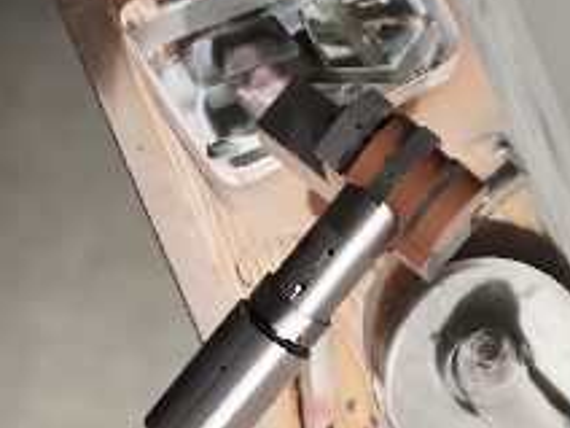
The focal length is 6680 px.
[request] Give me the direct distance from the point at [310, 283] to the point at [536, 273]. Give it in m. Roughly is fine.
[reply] 0.3 m
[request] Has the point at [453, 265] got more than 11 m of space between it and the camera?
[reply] No
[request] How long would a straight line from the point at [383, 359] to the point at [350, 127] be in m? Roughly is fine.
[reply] 0.3 m
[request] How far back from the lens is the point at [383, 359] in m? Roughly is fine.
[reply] 4.4 m
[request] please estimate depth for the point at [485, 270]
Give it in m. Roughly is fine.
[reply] 4.4 m
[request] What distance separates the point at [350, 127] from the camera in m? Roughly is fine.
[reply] 4.1 m
